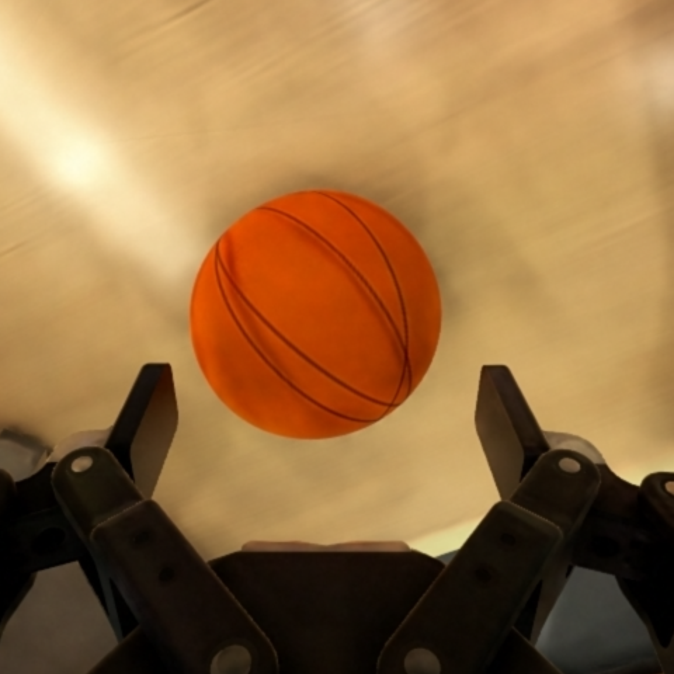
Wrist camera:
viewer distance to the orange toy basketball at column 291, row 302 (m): 0.168
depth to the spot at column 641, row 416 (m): 0.291
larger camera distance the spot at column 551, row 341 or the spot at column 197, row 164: spot at column 551, row 341
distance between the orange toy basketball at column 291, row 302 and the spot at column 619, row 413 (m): 0.200
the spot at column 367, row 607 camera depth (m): 0.095
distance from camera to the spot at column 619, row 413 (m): 0.290
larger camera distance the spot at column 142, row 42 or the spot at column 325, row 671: spot at column 142, row 42
